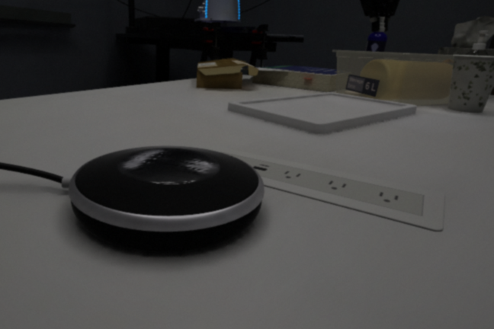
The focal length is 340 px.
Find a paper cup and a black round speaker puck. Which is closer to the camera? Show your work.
Paper cup: at (467, 80), depth ≈ 66.8 cm
Black round speaker puck: at (215, 187), depth ≈ 20.9 cm
Compare the depths: 20.9 < 66.8
Answer: black round speaker puck
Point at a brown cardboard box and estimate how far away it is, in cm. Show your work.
Pixel: (210, 71)
Endpoints: (196, 73), (257, 73)
Size in the image = 257 - 196 = 61 px
True size ≈ 15.5 cm
Distance from the camera = focal length * true size / size in the image = 340 * 15.5 / 61 = 86.4 cm
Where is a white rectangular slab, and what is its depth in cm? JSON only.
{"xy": [321, 115], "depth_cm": 54.1}
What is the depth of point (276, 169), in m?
0.321
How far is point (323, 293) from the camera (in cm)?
16.4
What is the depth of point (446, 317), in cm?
15.3
